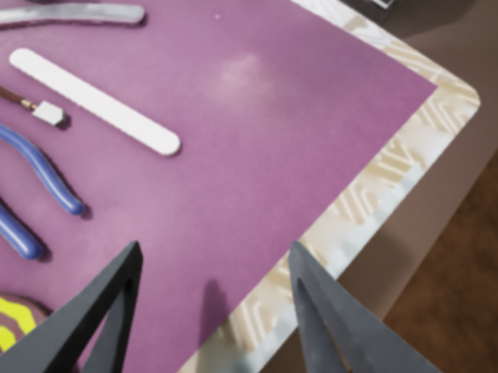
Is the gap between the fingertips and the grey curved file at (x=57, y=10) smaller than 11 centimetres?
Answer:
no
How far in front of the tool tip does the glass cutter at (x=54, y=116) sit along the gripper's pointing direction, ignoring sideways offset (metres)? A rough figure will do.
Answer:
It's 0.12 metres.
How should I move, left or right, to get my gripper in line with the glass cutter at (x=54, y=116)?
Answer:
The glass cutter at (x=54, y=116)? left.
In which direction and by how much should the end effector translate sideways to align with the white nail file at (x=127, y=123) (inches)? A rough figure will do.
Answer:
3 inches left.
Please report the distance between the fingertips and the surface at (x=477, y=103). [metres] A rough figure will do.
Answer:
Distance is 0.28 metres.
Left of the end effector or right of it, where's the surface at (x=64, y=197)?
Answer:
The answer is left.
